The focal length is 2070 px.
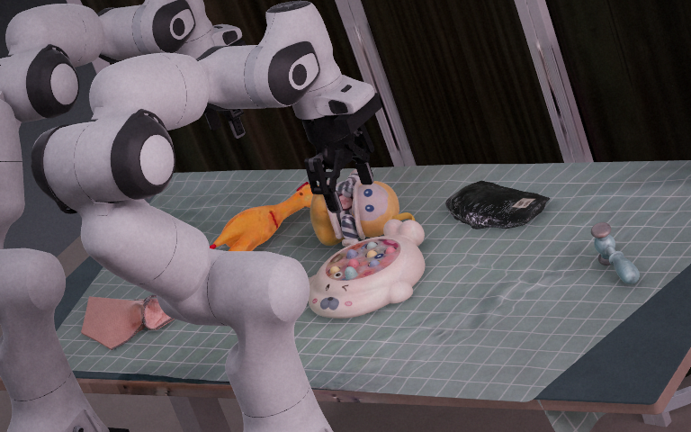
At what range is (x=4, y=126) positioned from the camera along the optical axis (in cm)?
330.9

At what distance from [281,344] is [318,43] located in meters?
0.467

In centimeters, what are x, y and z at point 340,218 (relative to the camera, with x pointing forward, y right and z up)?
(382.3, -0.9, -0.4)

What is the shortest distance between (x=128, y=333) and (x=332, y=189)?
735mm

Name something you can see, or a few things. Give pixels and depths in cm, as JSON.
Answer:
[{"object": "pink cloth", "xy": [129, 318], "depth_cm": 382.1}, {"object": "orange rubber chicken", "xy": [239, 234], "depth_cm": 393.4}]

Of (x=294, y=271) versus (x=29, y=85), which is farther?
(x=29, y=85)

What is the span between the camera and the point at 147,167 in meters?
2.746

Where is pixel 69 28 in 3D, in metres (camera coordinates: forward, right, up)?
(3.451, -0.460, 0.313)

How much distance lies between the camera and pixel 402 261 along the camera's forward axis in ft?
11.844

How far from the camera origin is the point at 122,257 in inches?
110.97

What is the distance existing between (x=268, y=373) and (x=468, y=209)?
81.5cm

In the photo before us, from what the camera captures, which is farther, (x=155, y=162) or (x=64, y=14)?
(x=64, y=14)

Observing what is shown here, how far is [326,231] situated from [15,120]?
69.8 centimetres

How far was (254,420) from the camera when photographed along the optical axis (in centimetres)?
309.2

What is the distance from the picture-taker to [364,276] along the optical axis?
3.597 meters

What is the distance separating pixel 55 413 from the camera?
11.098 ft

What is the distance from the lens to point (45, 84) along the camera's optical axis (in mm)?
3327
